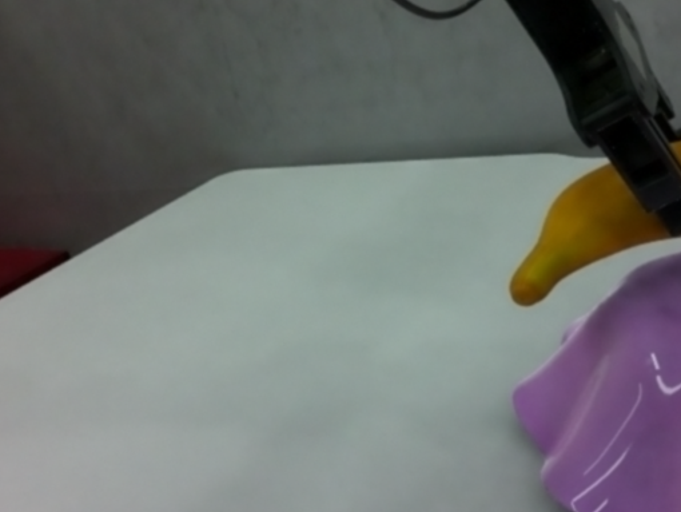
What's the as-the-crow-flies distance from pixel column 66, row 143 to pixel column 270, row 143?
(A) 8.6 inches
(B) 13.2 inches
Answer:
(B)
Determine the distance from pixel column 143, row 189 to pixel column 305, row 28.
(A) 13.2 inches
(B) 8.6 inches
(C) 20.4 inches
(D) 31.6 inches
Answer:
(A)
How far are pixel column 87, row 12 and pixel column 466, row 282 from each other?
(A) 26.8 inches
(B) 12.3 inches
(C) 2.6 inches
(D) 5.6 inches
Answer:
(A)
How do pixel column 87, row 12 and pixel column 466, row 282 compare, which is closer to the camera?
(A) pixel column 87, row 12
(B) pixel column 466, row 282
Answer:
(B)
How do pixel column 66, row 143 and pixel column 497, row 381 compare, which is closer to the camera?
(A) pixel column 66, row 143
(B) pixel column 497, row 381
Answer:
(B)
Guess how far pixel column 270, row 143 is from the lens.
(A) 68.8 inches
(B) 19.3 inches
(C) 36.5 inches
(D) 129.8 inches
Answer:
(C)
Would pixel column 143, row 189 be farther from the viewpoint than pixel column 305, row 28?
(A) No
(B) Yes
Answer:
(B)
